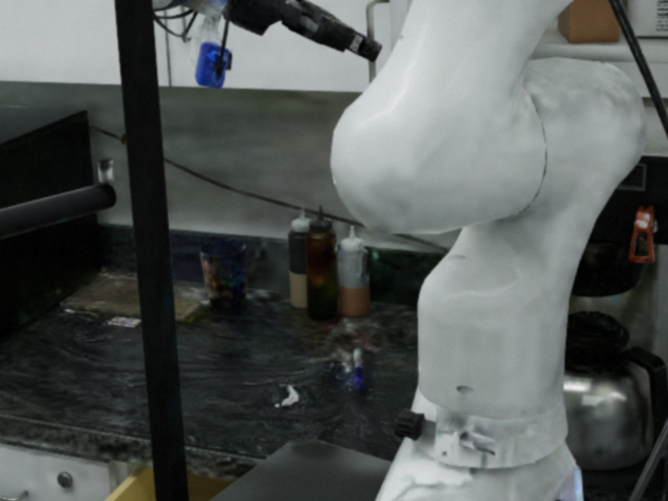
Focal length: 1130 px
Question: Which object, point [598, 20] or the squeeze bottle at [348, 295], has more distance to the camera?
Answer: The squeeze bottle at [348, 295], by depth.

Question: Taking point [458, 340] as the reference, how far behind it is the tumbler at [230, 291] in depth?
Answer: Roughly 122.8 cm farther from the camera.

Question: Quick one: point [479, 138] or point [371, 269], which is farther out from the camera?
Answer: point [371, 269]

